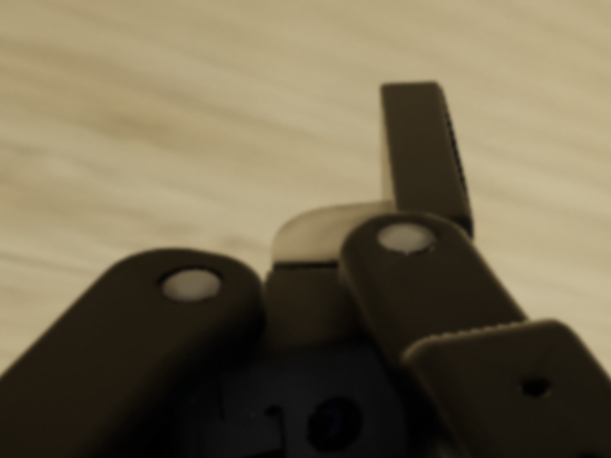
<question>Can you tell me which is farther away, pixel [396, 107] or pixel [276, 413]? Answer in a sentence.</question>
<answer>Pixel [396, 107] is more distant.</answer>
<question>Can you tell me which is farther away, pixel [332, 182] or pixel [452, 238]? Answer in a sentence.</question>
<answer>Pixel [332, 182] is more distant.</answer>
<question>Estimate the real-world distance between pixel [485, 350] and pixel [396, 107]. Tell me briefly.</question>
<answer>Roughly 6.1cm.</answer>
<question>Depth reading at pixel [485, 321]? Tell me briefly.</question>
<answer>Roughly 11.0cm from the viewpoint.</answer>
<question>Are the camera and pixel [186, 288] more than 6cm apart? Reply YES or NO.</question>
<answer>YES</answer>
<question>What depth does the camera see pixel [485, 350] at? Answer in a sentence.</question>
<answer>I'd estimate 9.9cm.</answer>
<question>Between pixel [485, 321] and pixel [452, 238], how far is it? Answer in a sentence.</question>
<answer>I get 1.4cm.</answer>
